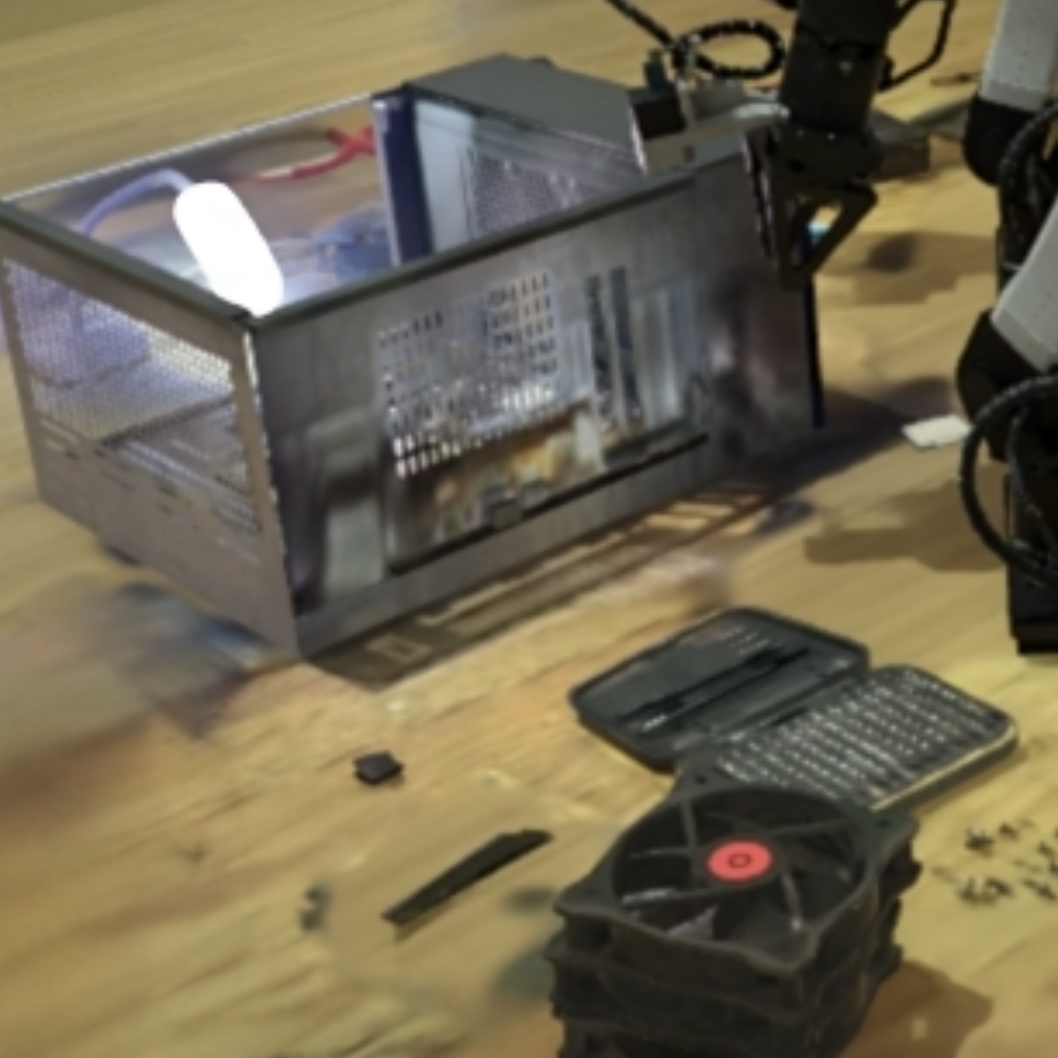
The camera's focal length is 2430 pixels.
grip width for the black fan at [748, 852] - 0.12m.
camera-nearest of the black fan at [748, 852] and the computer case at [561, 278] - The black fan.
